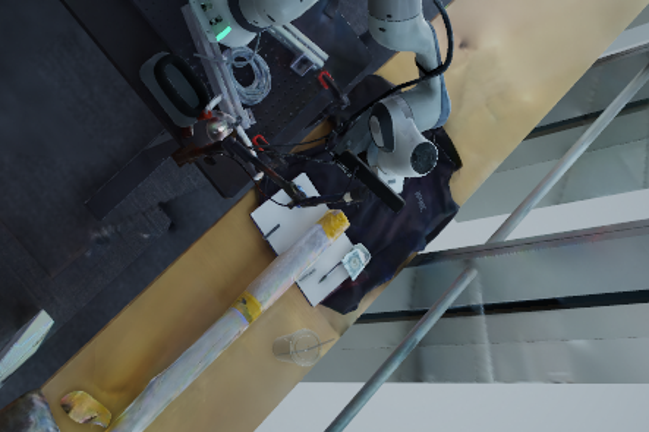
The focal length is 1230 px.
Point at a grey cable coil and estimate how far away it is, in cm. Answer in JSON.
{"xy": [260, 68], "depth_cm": 306.1}
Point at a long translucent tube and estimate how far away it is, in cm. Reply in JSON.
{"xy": [303, 258], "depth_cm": 315.4}
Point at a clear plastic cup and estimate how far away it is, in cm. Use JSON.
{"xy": [282, 349], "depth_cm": 310.2}
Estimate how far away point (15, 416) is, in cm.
278.4
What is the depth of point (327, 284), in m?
3.249
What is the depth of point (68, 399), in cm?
285.2
